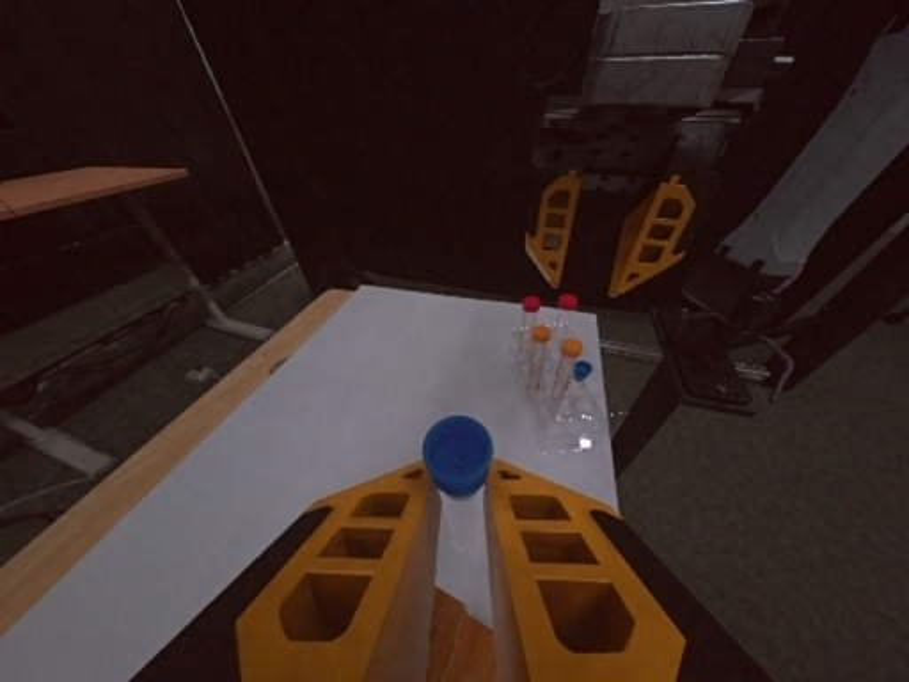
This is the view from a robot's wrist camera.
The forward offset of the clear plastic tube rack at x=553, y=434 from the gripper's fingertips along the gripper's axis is 173 millimetres.
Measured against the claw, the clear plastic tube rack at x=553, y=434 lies right.
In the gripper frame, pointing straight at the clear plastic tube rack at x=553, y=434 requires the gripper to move down.
